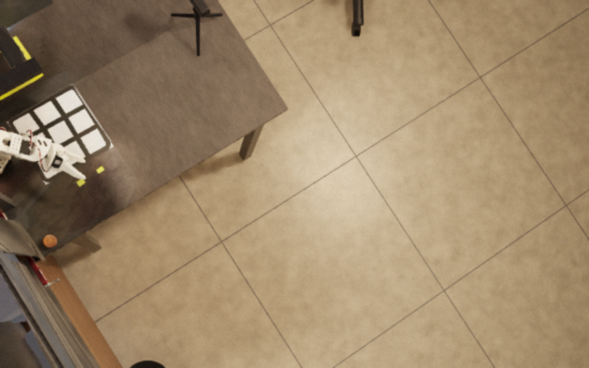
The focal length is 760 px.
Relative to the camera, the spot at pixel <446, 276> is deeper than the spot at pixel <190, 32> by 2.5 feet.
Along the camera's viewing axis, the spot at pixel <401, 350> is 9.2 feet out.
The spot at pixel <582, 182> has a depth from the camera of 9.8 feet.
